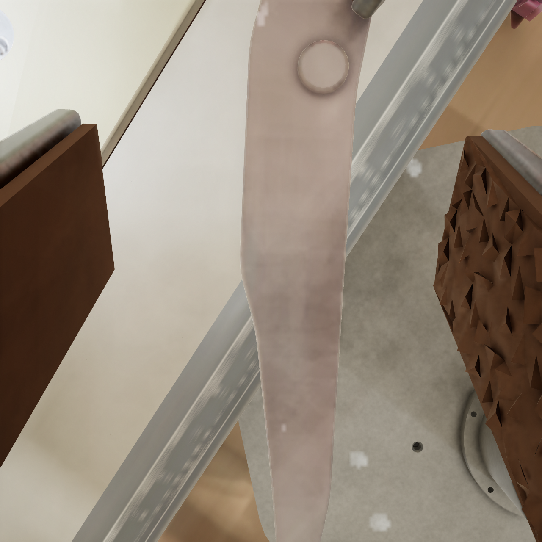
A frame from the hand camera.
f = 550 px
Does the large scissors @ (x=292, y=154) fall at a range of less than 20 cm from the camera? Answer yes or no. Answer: Yes.
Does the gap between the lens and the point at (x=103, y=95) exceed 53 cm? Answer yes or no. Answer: No.
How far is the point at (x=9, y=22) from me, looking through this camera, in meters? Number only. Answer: 0.247
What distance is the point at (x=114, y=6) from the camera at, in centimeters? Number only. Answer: 24.5
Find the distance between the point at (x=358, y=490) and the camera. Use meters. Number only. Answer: 0.630
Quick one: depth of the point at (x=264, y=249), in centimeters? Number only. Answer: 11.2
